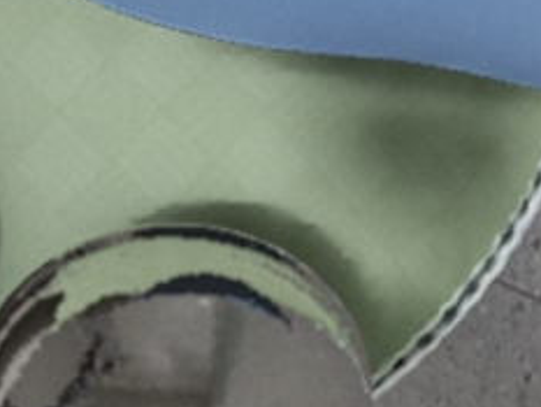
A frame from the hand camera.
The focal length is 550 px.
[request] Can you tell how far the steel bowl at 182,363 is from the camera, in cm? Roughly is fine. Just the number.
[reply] 11
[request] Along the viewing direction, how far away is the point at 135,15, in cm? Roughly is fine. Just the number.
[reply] 10
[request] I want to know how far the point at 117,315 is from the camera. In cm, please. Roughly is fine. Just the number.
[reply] 11
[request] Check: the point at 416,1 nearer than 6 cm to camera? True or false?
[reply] false
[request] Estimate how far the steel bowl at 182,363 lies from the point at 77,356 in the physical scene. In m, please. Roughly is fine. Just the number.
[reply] 0.02
